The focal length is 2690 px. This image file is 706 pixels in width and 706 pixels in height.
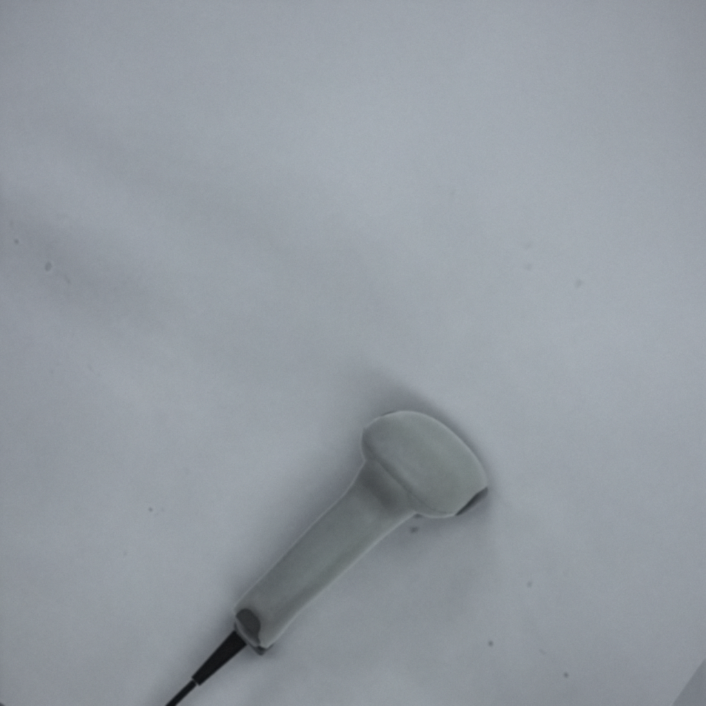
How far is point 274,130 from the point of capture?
1560 millimetres

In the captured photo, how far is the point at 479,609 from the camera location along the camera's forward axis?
147.7 centimetres

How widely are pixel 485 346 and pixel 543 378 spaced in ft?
0.125

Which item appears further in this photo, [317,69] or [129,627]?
[317,69]

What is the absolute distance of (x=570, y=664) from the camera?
1468mm

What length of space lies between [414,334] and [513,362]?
0.058 m

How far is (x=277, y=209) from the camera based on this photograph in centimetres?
154.5

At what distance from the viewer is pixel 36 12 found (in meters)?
1.582

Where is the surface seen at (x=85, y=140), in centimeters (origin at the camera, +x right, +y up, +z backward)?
(-15.5, 12.3, -155.8)

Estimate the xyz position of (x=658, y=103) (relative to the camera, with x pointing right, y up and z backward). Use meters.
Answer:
(0.177, 0.145, -1.563)

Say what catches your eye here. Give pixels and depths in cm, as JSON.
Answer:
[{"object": "barcode scanner", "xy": [429, 481], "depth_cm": 141.5}]

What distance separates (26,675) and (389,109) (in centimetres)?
38.7

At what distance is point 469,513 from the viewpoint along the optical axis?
149.3 cm

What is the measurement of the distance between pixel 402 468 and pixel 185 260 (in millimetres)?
209

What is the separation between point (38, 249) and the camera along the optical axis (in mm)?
1539

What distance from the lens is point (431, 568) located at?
58.44 inches
